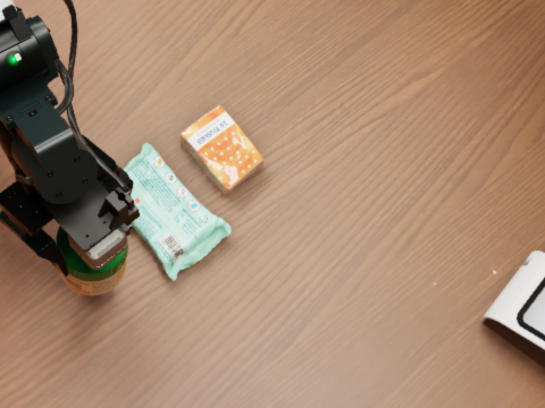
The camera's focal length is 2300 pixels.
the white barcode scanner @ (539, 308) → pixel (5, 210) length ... 0.53 m
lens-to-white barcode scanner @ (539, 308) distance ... 2.22 m
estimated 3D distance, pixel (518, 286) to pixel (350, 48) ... 0.31 m
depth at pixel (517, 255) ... 2.31 m
